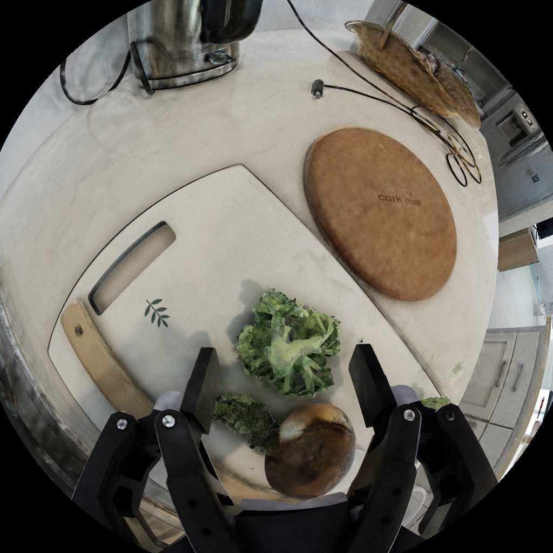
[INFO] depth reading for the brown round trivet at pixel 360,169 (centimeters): 16
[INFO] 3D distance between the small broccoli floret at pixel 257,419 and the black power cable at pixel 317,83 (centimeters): 33
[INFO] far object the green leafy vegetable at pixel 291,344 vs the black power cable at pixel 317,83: black power cable
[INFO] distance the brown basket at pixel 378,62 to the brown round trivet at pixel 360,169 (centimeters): 36
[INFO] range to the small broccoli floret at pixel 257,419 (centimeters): 9
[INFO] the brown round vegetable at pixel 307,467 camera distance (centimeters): 6
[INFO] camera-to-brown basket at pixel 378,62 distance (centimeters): 22
